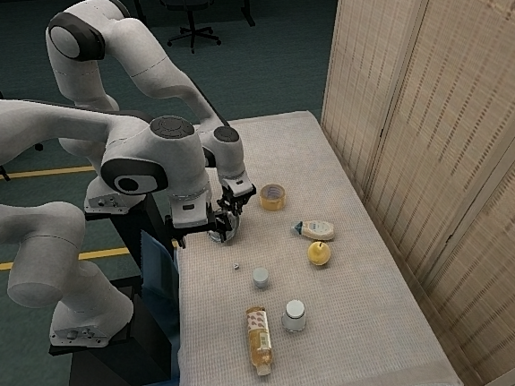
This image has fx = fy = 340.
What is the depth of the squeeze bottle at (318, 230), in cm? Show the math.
Physical size ≈ 12.4 cm
Endpoints: (299, 230), (334, 230)
Apparent size = 334 - 299 = 35 px
Distance = focal length × physical size / apparent size = 340 × 12.4 / 35 = 120.5 cm
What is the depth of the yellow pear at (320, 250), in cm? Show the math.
Physical size ≈ 7.3 cm
Endpoints: (310, 260), (327, 245)
Apparent size = √((327 - 310)² + (260 - 245)²) = 23 px
Distance = focal length × physical size / apparent size = 340 × 7.3 / 23 = 107.9 cm
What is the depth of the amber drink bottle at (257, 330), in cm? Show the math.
Physical size ≈ 15.5 cm
Endpoints: (254, 307), (262, 363)
Apparent size = √((262 - 254)² + (363 - 307)²) = 57 px
Distance = focal length × physical size / apparent size = 340 × 15.5 / 57 = 92.5 cm
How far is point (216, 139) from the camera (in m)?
0.931
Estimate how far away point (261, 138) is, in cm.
160.8
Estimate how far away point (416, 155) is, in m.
1.133
